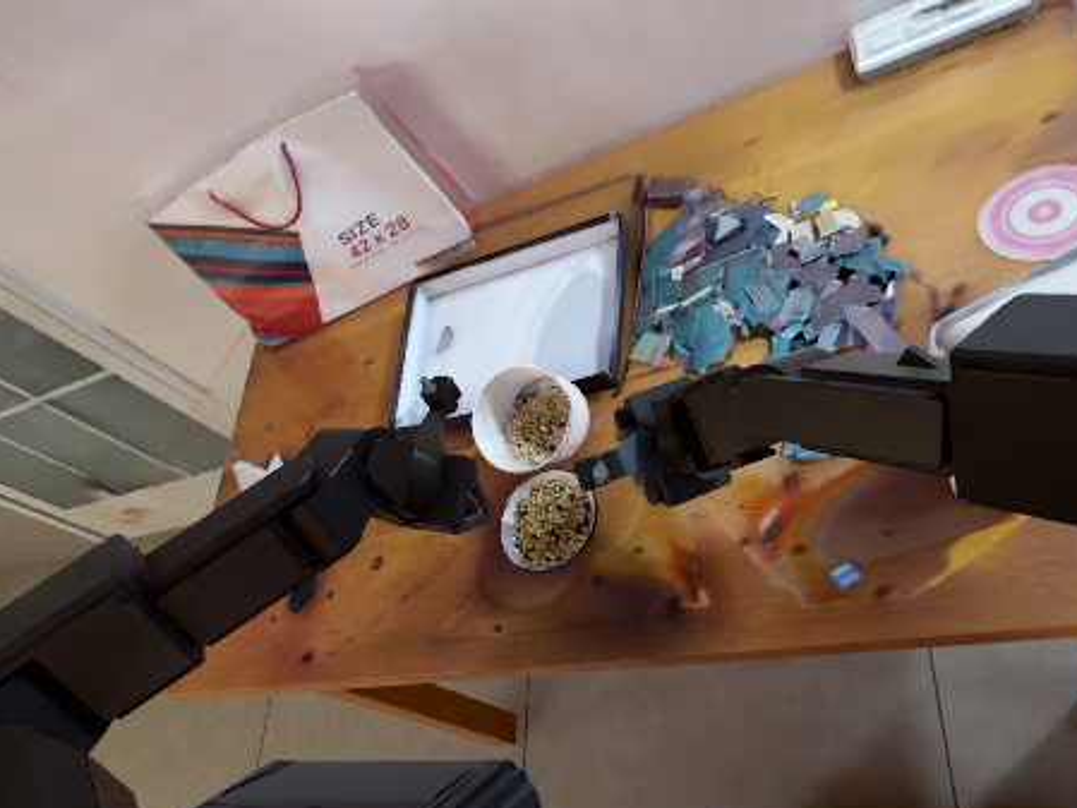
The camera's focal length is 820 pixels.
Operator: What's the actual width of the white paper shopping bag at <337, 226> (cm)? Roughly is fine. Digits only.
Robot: 28
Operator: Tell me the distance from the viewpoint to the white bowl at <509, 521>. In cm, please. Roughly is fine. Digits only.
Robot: 90
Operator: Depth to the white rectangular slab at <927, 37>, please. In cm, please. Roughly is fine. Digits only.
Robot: 89
